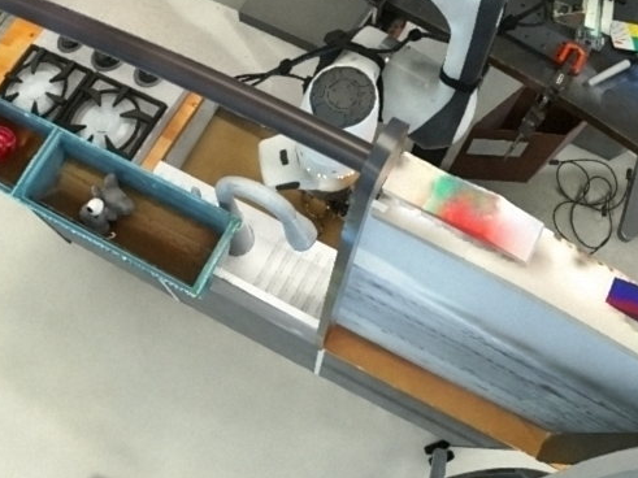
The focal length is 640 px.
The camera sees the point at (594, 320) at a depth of 38.2 cm.
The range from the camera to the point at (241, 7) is 163.2 cm.
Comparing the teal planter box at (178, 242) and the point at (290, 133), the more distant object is the teal planter box at (178, 242).
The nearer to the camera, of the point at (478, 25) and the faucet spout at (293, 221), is the point at (478, 25).
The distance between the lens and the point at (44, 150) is 72.5 cm.
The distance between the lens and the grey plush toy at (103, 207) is 73.0 cm.
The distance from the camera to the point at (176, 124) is 93.5 cm.
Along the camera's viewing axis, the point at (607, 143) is 151.9 cm out.
